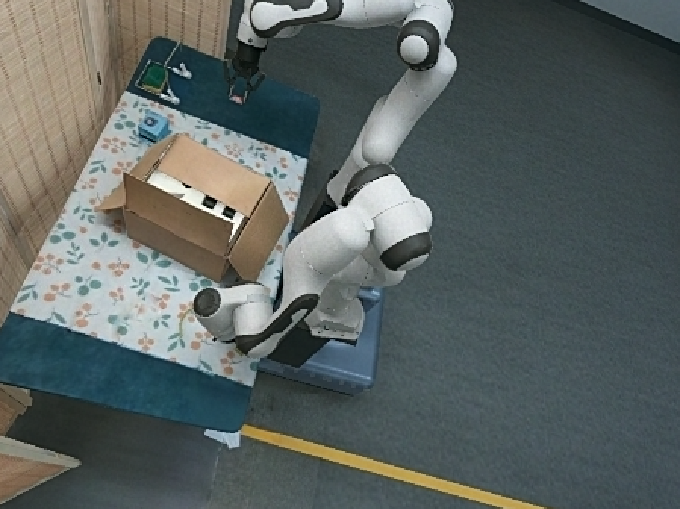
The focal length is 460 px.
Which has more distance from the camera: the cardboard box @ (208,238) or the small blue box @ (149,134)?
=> the small blue box
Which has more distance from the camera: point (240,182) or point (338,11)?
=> point (240,182)
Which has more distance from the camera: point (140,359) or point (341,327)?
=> point (341,327)
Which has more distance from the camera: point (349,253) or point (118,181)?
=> point (118,181)
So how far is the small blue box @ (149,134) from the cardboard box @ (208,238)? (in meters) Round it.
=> 0.5m
